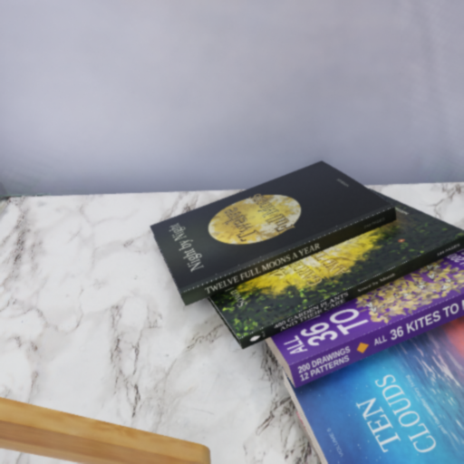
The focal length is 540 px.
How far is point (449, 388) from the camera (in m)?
0.394
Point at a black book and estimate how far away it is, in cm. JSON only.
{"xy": [229, 238], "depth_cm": 52.9}
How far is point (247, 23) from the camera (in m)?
0.544
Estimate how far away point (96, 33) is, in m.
0.566
